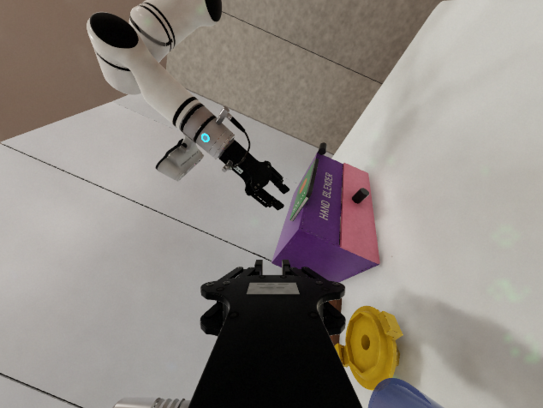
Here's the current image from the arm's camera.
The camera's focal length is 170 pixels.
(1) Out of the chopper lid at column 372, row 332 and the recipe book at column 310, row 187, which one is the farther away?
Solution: recipe book
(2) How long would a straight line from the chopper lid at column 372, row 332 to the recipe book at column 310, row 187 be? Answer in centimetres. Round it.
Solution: 18
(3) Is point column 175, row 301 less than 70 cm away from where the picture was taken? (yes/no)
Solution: Yes
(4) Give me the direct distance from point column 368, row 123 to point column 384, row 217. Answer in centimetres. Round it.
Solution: 38
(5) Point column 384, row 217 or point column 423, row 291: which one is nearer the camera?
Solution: point column 423, row 291
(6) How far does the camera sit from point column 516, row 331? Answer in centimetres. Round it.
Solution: 11
